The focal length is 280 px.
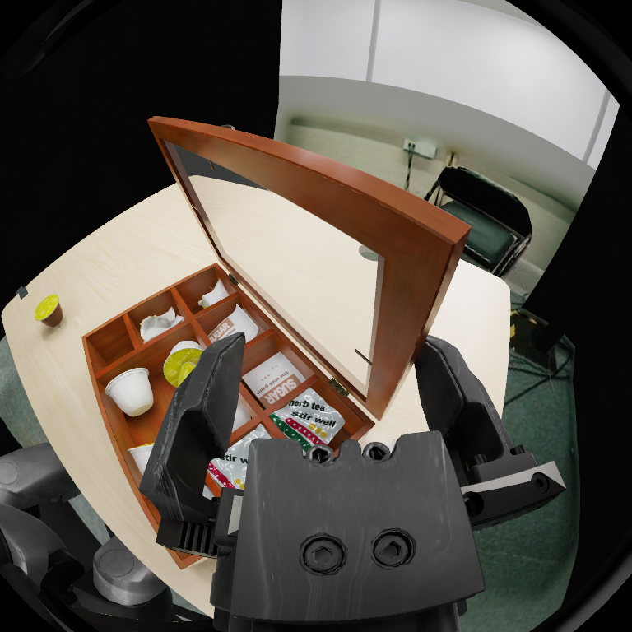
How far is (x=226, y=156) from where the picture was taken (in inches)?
4.09

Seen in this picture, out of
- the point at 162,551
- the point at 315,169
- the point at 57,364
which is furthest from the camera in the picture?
the point at 57,364

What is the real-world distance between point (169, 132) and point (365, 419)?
261mm

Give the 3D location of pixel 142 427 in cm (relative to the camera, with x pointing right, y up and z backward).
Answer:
(-17.7, -11.4, -23.4)

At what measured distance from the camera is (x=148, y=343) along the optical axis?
247 millimetres

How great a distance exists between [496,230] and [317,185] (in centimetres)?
144.1

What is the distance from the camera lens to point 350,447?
45 mm

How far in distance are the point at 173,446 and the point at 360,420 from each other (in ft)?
0.589

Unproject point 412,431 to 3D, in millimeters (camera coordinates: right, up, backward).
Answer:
(98, -117, -257)

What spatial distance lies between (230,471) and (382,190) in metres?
0.209

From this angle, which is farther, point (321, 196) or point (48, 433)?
point (48, 433)

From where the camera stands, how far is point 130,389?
220 mm

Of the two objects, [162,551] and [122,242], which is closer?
[162,551]

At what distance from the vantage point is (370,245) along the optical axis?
0.073 meters

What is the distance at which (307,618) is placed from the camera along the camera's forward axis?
0.068 ft

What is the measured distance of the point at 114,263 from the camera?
0.400 m

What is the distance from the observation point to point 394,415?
0.881 ft
